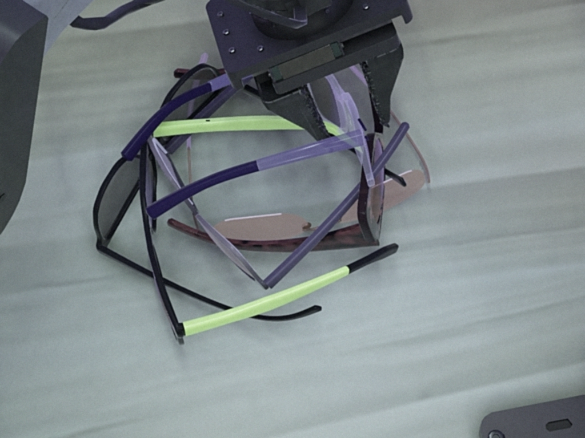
Query: Estimate the distance from the camera to the dark purple glasses at (251, 273). Measure in mm.
Result: 955mm
Query: What's the as-the-crow-flies distance from the black sunglasses at (249, 309) to the clear frame sunglasses at (332, 98) (mm)?
Result: 150mm
Query: In this image, is the clear frame sunglasses at (332, 98) over 2000mm away from the camera? Reply YES or NO.
Result: NO
Query: So how far away from us is the spot at (531, 180) in this picture (mm)?
Result: 1044mm
Query: Depth of the black sunglasses at (249, 309) from the viewer (mm)?
Result: 952mm
Query: Tell me the distance from the viewpoint to the spot at (107, 271). Measure in mm.
Result: 1023mm
Query: Need depth of the spot at (227, 120) from the camera. Measure in mm.
Result: 1022mm
Query: depth of the spot at (245, 397)
Measure in mm.
Result: 994mm
